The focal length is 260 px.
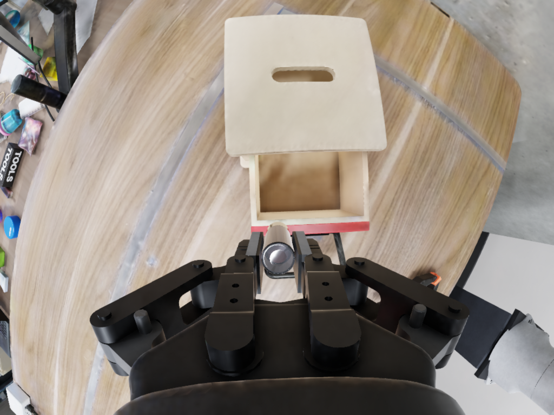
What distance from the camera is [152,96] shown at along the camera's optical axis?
32.4cm

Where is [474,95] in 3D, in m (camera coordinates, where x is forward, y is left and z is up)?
(0.333, -0.348, 0.197)

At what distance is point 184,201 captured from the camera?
0.333 m

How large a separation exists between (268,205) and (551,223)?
110.9cm

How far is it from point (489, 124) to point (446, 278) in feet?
0.927

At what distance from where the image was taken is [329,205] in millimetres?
325

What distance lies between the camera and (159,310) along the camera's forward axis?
0.270ft

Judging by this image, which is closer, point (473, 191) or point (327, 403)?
point (327, 403)

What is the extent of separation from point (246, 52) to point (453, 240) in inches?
15.40

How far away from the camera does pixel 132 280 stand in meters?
0.338

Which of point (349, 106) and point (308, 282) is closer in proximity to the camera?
point (308, 282)

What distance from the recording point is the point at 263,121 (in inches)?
8.66

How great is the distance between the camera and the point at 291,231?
9.40 inches

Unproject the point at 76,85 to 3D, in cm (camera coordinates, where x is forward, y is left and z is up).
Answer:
(31.8, 34.5, 21.0)

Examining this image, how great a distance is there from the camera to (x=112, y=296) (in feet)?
1.110

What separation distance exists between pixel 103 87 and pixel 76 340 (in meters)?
0.458

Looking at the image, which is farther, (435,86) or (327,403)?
(435,86)
